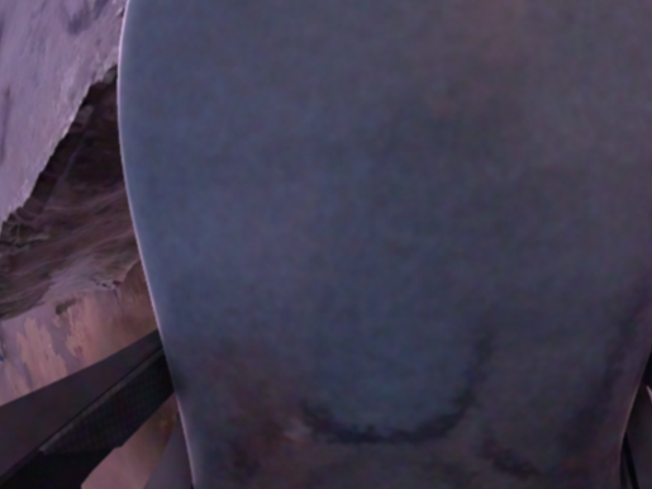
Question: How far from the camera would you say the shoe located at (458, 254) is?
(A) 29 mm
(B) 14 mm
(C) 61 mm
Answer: C

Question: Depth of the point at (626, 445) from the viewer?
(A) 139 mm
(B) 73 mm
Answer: B

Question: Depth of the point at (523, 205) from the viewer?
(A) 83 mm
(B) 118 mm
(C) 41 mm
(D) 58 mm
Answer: D

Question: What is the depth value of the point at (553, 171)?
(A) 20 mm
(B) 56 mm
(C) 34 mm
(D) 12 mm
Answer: B

